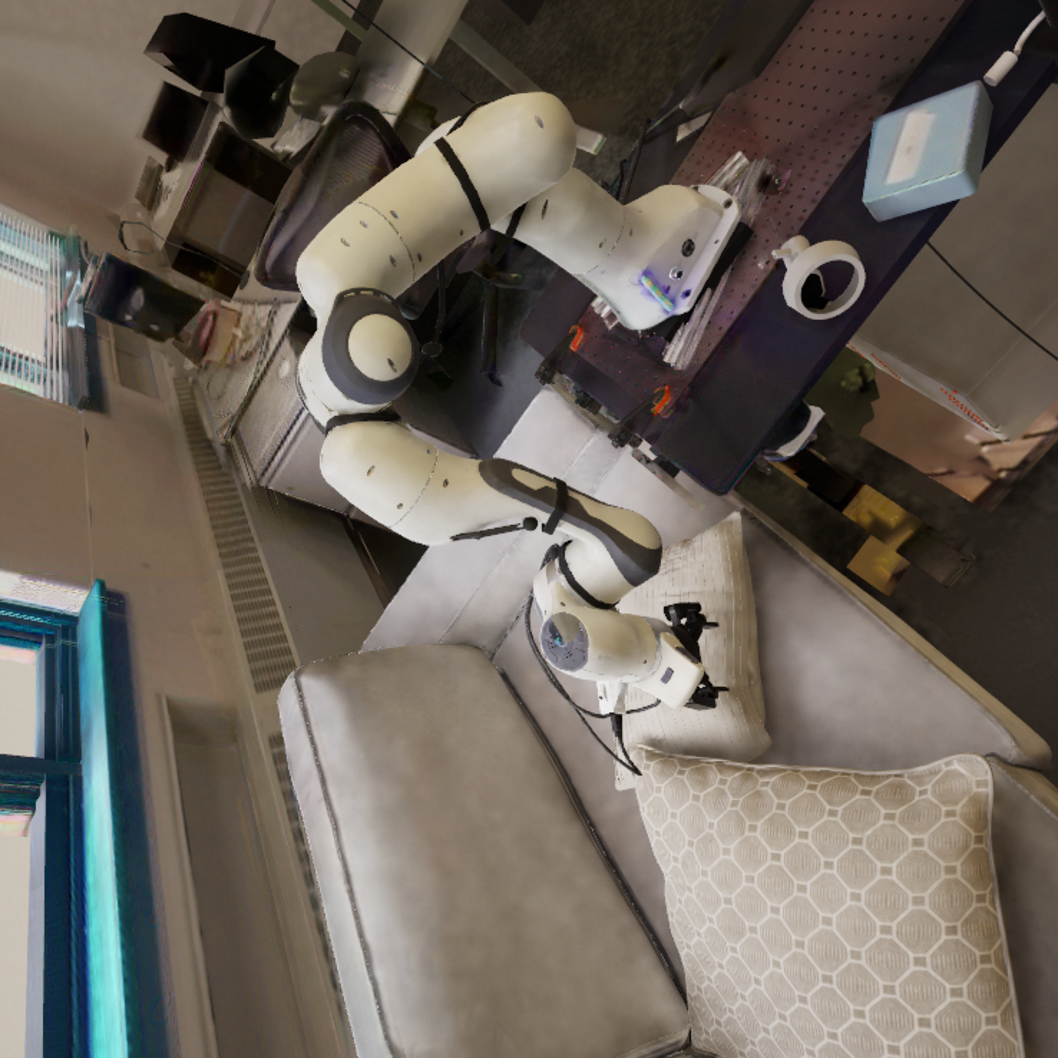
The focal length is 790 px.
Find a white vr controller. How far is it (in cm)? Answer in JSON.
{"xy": [794, 254], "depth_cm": 100.5}
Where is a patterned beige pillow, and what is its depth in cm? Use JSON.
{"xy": [879, 997], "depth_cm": 90.8}
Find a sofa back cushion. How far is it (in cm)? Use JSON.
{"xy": [466, 1008], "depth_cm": 113.6}
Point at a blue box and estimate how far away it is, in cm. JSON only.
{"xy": [902, 172], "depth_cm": 92.1}
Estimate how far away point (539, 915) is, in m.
1.26
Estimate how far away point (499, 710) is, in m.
1.64
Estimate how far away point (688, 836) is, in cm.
112.0
